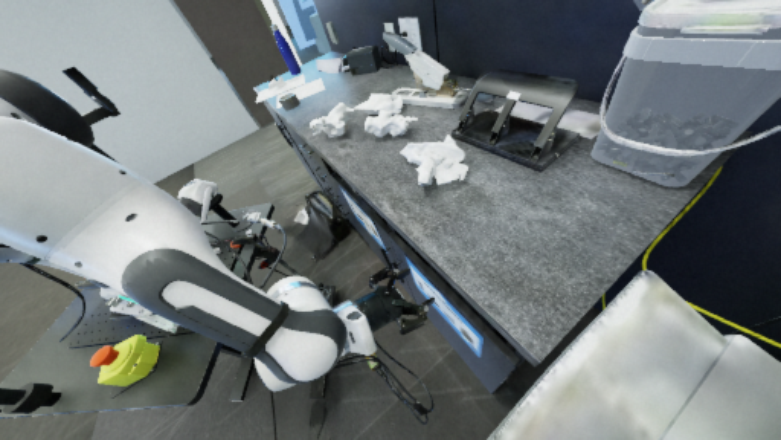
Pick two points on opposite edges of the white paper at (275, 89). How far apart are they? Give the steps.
Actual size ≈ 32.1 cm
Edge pixels: (256, 98), (304, 78)
Size in pixels = sqrt((304 - 256)^2 + (98 - 78)^2) = 52 px
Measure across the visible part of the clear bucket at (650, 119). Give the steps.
Actual size ≈ 24.0 cm
Edge pixels: (684, 186), (688, 33)
Size in pixels = sqrt((688 - 684)^2 + (186 - 33)^2) = 153 px
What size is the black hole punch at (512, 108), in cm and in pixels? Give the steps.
Actual size ≈ 27.1 cm
Edge pixels: (471, 92), (579, 135)
Size in pixels = sqrt((579 - 471)^2 + (135 - 92)^2) = 116 px
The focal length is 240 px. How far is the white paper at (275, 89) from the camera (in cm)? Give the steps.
Depth = focal length * actual size / size in pixels = 240 * 32.1 / 52 = 148.2 cm
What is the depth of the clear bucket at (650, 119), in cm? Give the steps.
Depth = focal length * actual size / size in pixels = 240 * 24.0 / 153 = 37.6 cm
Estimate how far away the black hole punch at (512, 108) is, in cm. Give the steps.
Depth = focal length * actual size / size in pixels = 240 * 27.1 / 116 = 56.1 cm
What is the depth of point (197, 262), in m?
0.243
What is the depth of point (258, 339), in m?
0.263
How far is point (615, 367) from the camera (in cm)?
25.0
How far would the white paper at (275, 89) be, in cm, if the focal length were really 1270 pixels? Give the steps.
Depth = focal length * actual size / size in pixels = 1270 * 32.1 / 52 = 784.0 cm
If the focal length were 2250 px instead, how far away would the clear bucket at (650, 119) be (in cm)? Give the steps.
Depth = focal length * actual size / size in pixels = 2250 * 24.0 / 153 = 352.9 cm
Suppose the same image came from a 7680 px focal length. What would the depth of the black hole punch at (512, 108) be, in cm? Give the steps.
Depth = focal length * actual size / size in pixels = 7680 * 27.1 / 116 = 1794.2 cm
